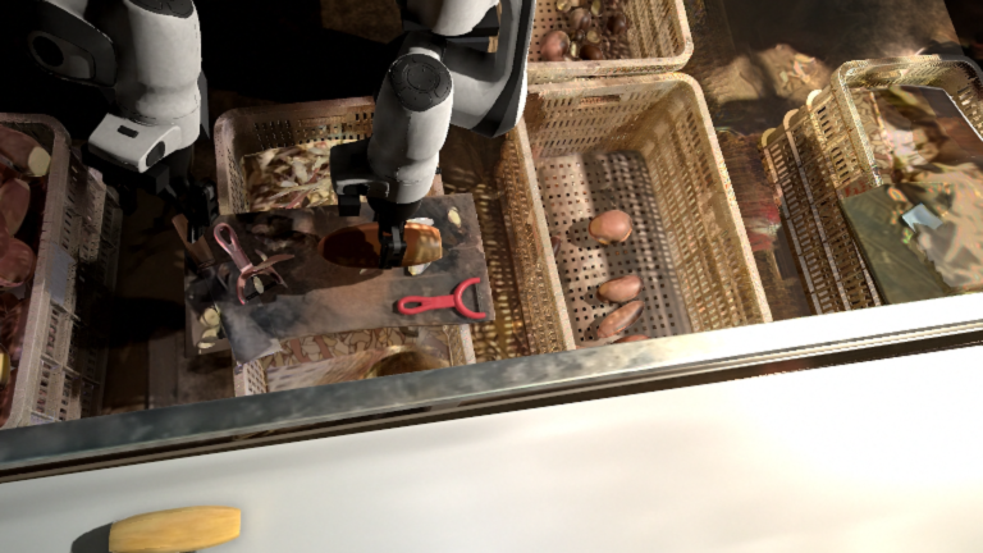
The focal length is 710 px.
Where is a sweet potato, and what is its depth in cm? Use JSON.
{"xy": [341, 248], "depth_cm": 102.3}
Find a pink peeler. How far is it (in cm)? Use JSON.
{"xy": [248, 268], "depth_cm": 110.1}
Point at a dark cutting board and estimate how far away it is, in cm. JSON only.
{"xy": [293, 315], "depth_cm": 109.6}
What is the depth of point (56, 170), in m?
1.145
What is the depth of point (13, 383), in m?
1.101
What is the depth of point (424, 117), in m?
0.777
